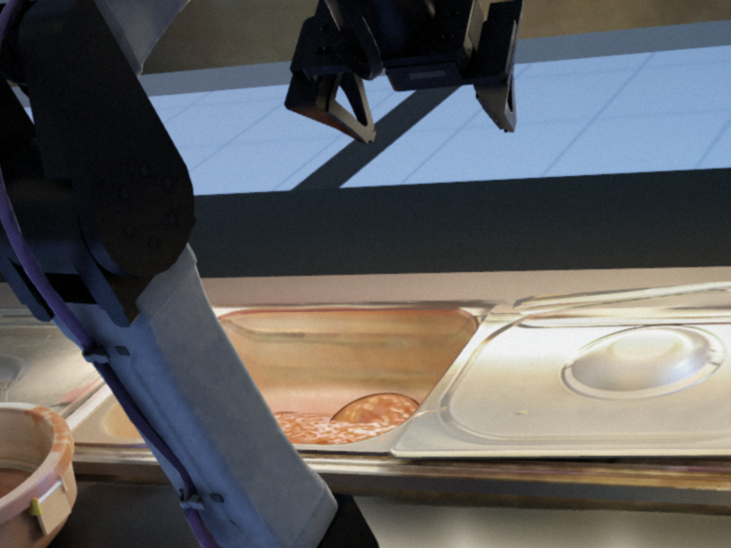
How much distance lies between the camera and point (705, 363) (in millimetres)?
1212

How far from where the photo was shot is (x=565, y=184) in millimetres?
1723

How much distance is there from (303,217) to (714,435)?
788mm

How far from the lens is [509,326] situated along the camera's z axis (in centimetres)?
137.5

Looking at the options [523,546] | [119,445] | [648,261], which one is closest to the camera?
[523,546]

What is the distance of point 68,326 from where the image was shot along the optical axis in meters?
0.720

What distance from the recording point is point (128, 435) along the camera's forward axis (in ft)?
4.713

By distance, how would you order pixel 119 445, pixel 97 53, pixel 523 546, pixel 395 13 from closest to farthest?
pixel 97 53 < pixel 395 13 < pixel 523 546 < pixel 119 445

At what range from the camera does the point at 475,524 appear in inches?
44.96

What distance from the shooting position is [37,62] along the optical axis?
0.665m

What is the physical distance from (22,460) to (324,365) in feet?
1.055

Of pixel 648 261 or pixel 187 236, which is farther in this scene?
pixel 648 261

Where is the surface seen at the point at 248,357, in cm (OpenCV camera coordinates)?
(-11.4, 8.2, 156.3)

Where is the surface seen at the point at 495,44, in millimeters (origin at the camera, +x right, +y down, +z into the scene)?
(76, -134, 928)

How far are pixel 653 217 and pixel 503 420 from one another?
1.463ft

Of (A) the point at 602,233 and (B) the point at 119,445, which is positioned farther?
(A) the point at 602,233

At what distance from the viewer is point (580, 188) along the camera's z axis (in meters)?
1.700

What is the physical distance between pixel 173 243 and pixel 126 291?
30 mm

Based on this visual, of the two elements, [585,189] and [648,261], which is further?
[585,189]

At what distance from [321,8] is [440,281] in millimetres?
591

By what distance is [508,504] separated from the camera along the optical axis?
1.156m

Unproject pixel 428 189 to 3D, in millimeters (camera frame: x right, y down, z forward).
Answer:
(72, -95, 1805)

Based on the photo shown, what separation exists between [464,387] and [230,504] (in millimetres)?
502
